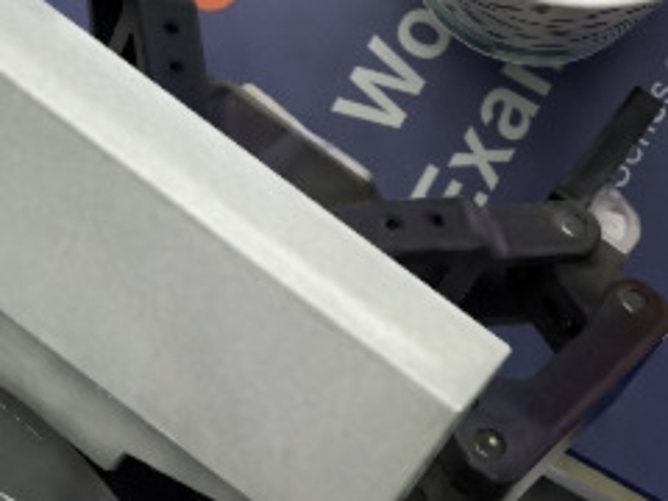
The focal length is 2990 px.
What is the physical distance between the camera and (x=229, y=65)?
669 millimetres

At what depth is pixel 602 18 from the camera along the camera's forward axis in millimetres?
591

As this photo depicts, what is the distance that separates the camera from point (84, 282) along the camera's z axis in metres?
0.436

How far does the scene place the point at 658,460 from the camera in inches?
25.86

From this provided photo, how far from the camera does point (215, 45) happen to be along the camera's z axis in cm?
67.0

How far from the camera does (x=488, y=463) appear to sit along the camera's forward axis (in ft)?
1.724

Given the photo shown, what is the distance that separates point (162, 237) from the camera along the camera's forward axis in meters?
0.428

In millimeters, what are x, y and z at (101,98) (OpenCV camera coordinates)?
(-34, -22, 433)

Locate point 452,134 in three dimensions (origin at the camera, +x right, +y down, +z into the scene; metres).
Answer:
(0.026, -0.026, 0.668)

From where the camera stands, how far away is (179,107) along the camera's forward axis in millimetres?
441

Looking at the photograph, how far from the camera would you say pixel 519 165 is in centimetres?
66.7
